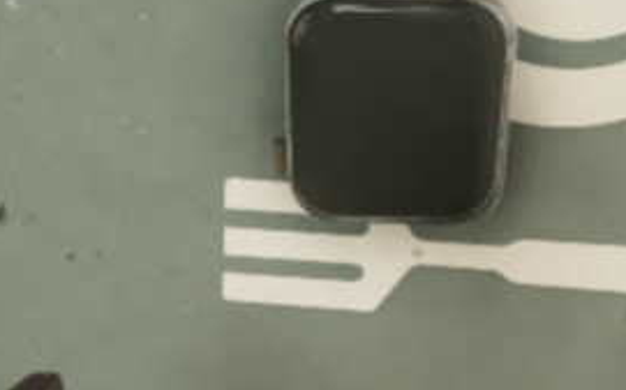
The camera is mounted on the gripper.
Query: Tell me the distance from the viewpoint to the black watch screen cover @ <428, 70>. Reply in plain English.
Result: The camera's distance to the black watch screen cover @ <428, 70> comes out to 182mm.
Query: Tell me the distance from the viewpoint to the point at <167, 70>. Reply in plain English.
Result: The camera's distance to the point at <167, 70> comes out to 199mm.
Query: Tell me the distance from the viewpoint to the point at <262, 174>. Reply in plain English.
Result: The camera's distance to the point at <262, 174> comes out to 209mm.
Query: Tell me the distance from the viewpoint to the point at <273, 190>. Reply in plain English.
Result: The camera's distance to the point at <273, 190> comes out to 211mm.
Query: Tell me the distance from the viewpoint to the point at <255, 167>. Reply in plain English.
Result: The camera's distance to the point at <255, 167> comes out to 209mm.
